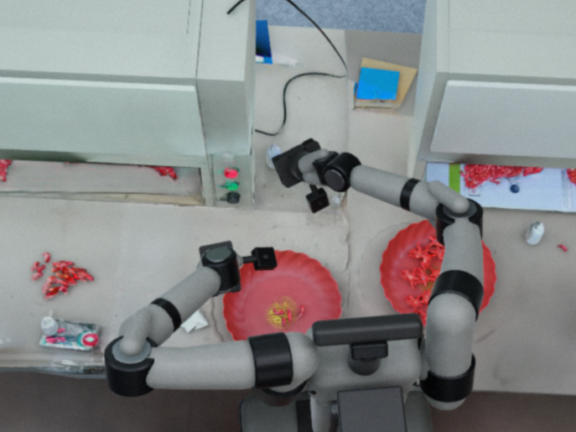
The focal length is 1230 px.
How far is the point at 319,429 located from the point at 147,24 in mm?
839

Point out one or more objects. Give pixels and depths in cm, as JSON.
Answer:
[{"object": "flat rectangular block", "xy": [74, 335], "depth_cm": 260.7}, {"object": "blue rectangular slab", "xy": [374, 80], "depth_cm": 284.3}, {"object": "red bowl", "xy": [395, 283], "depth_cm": 266.4}, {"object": "grey boxy machine", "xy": [38, 49], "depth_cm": 220.2}, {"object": "flat tan cardboard", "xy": [409, 75], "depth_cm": 285.5}]

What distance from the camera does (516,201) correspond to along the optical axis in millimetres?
2728

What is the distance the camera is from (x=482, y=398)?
129.69 inches

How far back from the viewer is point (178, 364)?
198.7cm

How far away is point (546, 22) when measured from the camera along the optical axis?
2.226 m

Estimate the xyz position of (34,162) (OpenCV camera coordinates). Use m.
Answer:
(-0.563, -0.120, 2.763)

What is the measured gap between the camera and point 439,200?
229.2 cm

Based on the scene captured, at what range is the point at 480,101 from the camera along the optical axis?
2.261 metres

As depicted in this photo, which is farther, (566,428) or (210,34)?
(566,428)

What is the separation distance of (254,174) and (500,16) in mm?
729

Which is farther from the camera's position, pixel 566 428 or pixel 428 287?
pixel 566 428

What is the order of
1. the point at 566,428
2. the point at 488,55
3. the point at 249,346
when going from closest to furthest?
the point at 249,346 < the point at 488,55 < the point at 566,428

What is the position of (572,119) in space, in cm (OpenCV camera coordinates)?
(53.8, -18.2, 231.1)

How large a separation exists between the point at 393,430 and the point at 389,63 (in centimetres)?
110.5

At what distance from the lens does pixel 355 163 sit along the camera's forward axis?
2434mm

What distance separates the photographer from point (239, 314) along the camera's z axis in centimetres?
263.7

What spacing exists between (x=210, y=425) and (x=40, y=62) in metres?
1.375
